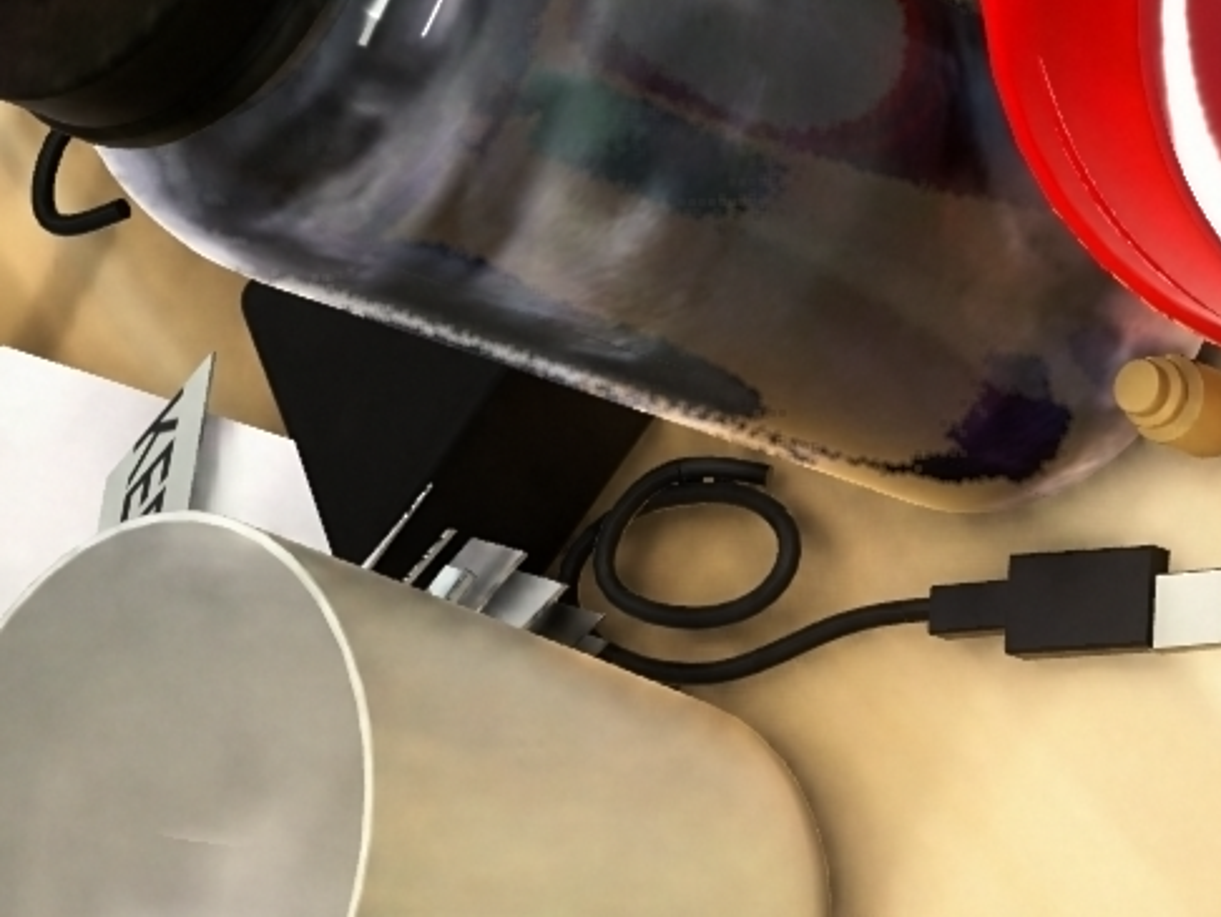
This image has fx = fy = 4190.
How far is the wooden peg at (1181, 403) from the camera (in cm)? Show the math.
True size ≈ 1.4 cm
Edges: (1165, 444), (1198, 362)
Size in pixels = √((1198 - 1165)² + (444 - 362)²) = 88 px
Distance from the camera = focal length · true size / size in pixels = 4190 · 1.4 / 88 = 66.7 cm
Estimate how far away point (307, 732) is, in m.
0.68
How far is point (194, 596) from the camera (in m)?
0.65
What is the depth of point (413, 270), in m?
0.56
